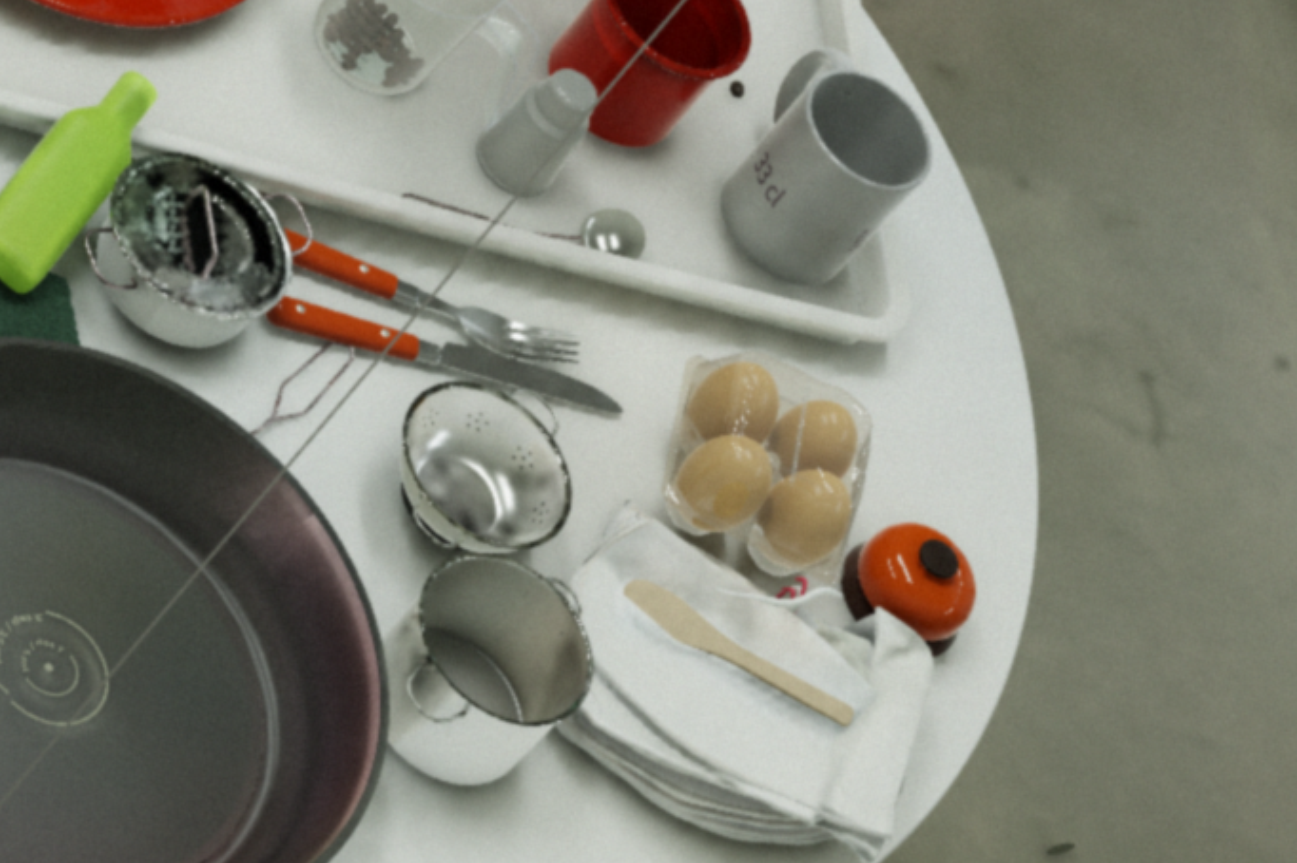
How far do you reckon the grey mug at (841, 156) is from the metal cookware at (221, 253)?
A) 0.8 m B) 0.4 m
B
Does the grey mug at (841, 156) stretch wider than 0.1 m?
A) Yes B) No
B
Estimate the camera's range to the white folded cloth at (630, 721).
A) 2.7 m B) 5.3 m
A
